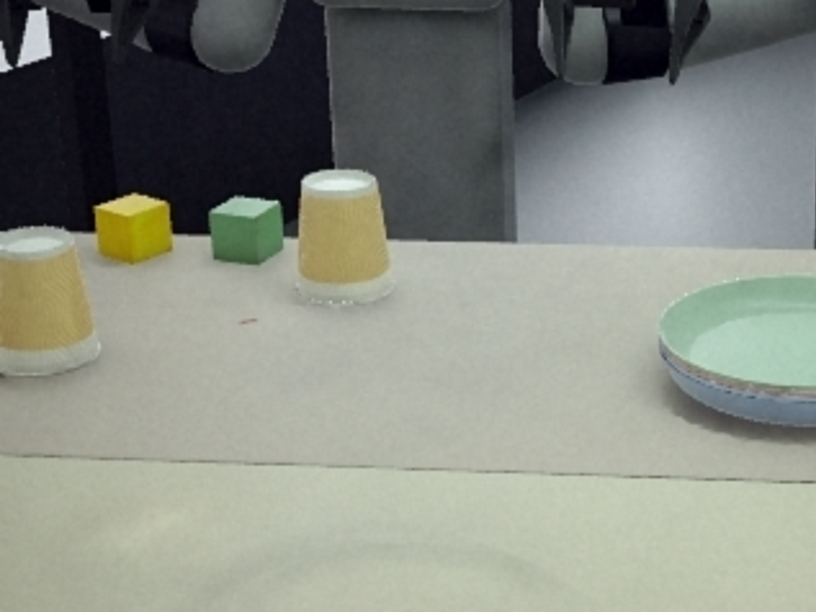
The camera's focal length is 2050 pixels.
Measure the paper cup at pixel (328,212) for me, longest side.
0.3 ft.
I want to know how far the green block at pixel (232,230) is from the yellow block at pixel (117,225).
0.3 ft.
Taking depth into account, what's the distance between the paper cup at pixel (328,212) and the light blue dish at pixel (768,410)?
1.2 ft.
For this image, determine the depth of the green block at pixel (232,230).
4.9 ft.
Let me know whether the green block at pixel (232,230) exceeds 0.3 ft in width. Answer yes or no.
No.
